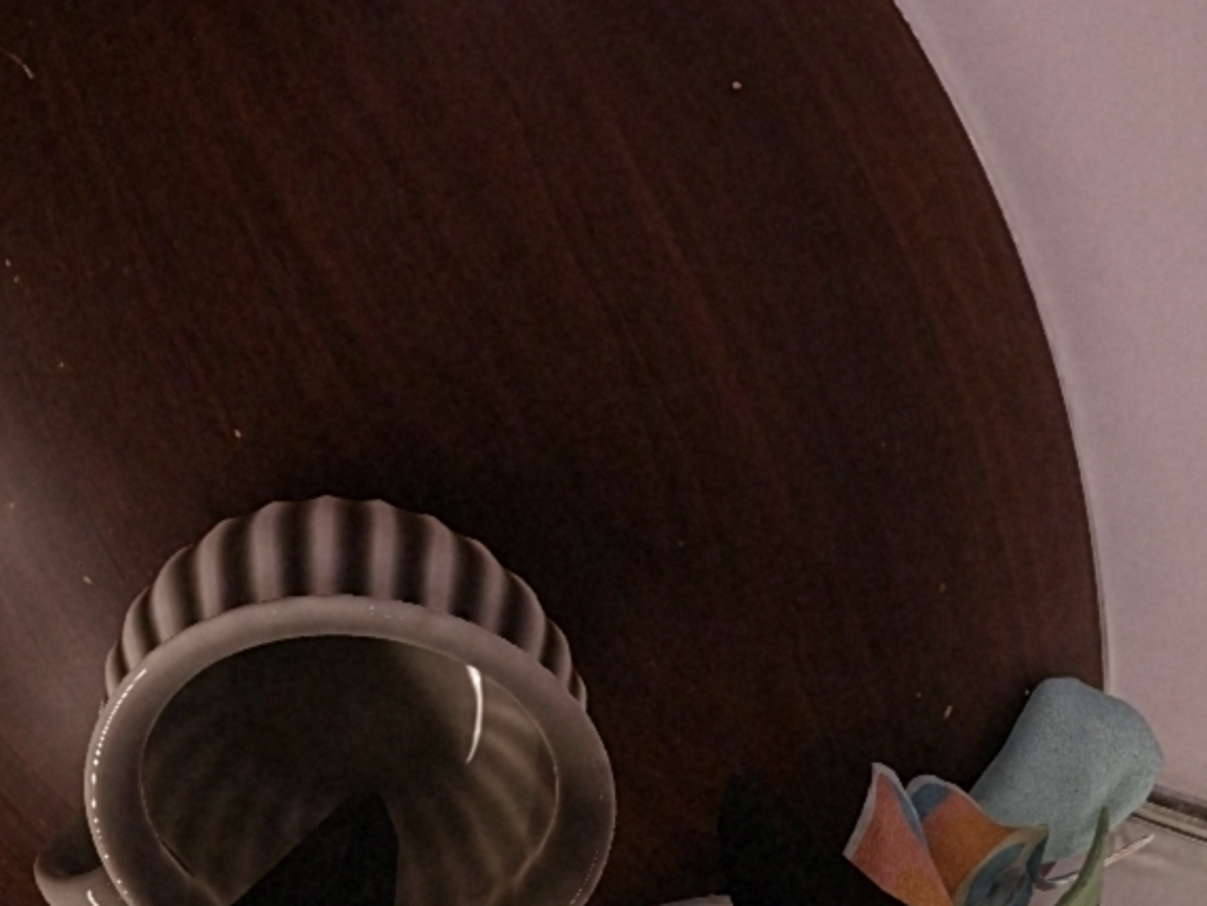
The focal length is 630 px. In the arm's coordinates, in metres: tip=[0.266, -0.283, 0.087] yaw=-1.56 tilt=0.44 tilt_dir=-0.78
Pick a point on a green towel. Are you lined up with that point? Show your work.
Green towel: pixel (1104, 820)
Where the gripper would land: (462, 665)
Offset right in the image ~ 0.257 m
Offset up in the image ~ -0.131 m
Image right, in the arm's axes = (cos(yaw), sin(yaw)) = (cos(-1.56), sin(-1.56)) = (0.011, -1.000)
Image up, in the arm's axes = (-sin(yaw), cos(yaw)) = (1.000, 0.011)
Move = offset right * image right + offset up * image up = 0.257 * (0.011, -1.000) + (-0.131) * (1.000, 0.011) = (-0.128, -0.258) m
New position = tip + move = (0.266, -0.283) + (-0.128, -0.258) = (0.138, -0.541) m
Distance to move = sqrt((-0.128)**2 + (-0.258)**2) = 0.288 m
Lined up (within 0.02 m)? 0.288 >= 0.02, so no
